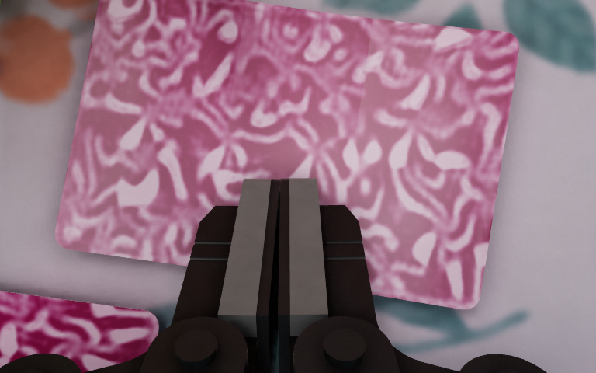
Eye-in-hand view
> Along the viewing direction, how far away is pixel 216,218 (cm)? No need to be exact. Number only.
10
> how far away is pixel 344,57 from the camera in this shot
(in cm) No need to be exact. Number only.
12
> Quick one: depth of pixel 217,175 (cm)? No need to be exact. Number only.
12
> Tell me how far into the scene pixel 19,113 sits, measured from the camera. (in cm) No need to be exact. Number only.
12
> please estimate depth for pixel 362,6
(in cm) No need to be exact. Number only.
12
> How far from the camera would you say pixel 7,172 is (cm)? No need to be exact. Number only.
12
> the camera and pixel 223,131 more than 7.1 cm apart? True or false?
true
